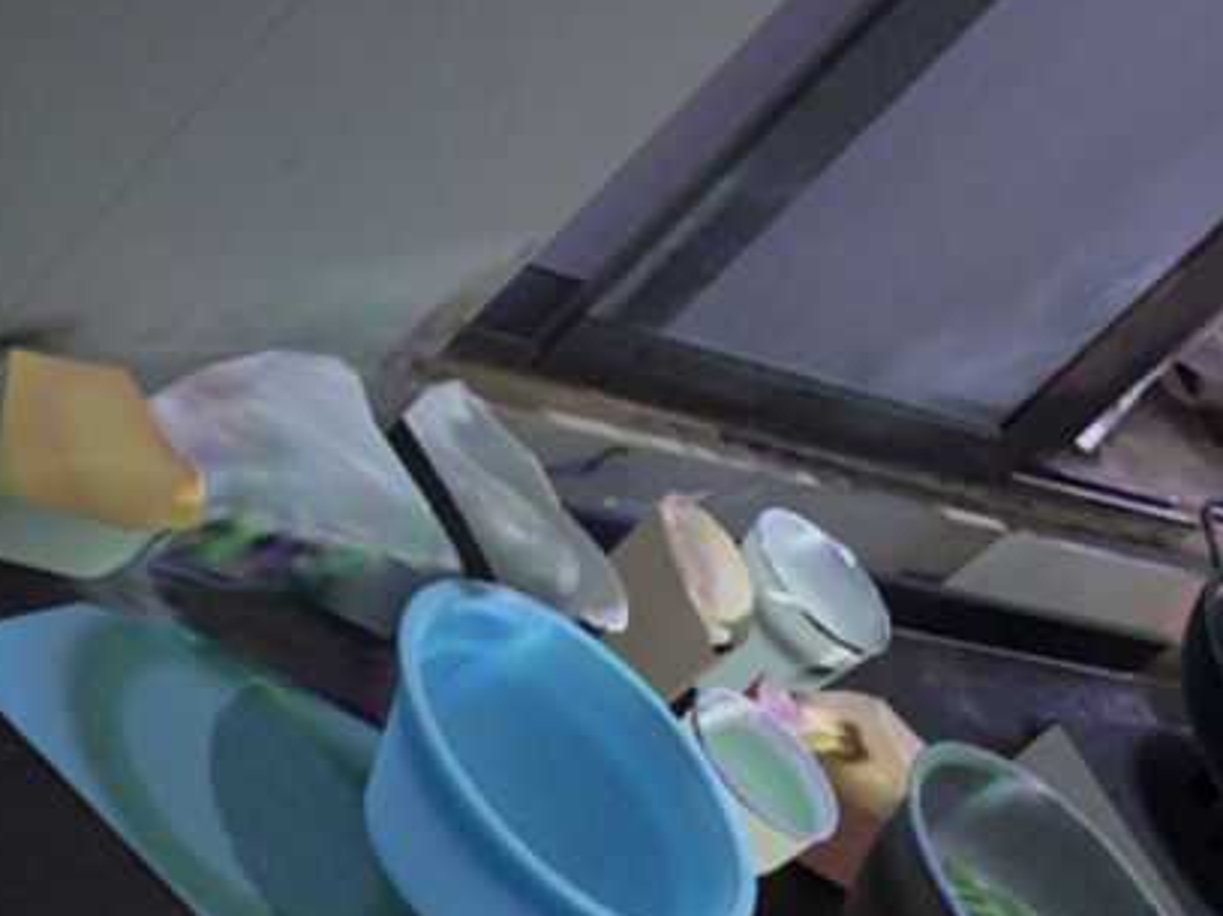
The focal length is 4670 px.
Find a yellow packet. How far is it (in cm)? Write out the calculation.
Position in the image: (121, 491)
Opposite edges: (52, 570), (89, 363)
Apparent span = sqrt((89 - 52)^2 + (570 - 363)^2) = 210 px
Physical span: about 13.1 cm
Depth = focal length * physical span / apparent span = 4670 * 13.1 / 210 = 291.3 cm
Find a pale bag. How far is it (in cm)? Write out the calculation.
Position in the image: (308, 512)
Opposite edges: (189, 561), (390, 450)
Apparent span = sqrt((390 - 189)^2 + (561 - 450)^2) = 230 px
Physical span: about 15.5 cm
Depth = focal length * physical span / apparent span = 4670 * 15.5 / 230 = 314.7 cm
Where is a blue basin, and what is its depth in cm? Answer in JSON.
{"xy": [563, 800], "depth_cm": 306.2}
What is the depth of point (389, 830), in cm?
291.1
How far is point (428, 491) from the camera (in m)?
3.111
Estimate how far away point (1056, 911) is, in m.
3.366
